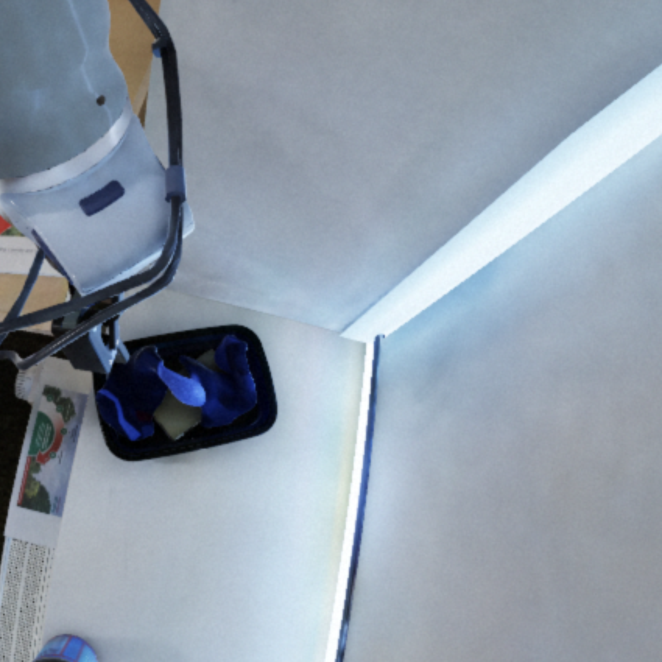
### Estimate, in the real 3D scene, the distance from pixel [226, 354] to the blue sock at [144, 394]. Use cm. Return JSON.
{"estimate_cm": 11}

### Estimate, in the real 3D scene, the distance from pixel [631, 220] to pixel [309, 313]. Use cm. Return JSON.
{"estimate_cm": 46}

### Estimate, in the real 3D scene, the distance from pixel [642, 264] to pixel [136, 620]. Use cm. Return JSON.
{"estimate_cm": 64}

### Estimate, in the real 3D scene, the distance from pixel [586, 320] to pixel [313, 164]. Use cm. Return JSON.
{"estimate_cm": 26}

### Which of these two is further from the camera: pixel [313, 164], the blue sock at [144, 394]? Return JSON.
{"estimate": "blue sock at [144, 394]"}

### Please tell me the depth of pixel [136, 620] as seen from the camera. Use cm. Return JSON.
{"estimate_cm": 51}

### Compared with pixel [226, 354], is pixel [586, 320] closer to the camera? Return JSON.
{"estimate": true}

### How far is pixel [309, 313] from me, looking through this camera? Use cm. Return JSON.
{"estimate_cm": 71}

